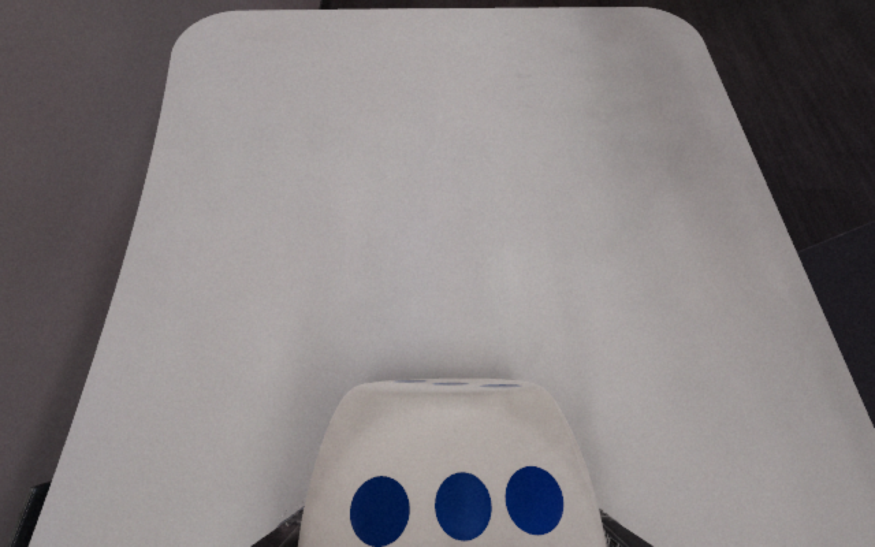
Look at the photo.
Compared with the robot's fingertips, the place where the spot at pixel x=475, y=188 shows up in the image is higher.
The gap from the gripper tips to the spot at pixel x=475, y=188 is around 17.6 cm.
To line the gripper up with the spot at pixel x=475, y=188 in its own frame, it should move 2.3 cm right and 14.0 cm up.
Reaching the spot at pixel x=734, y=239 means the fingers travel 19.4 cm right, 10.2 cm up and 9.0 cm forward.
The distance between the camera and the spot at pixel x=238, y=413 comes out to 15.3 cm.
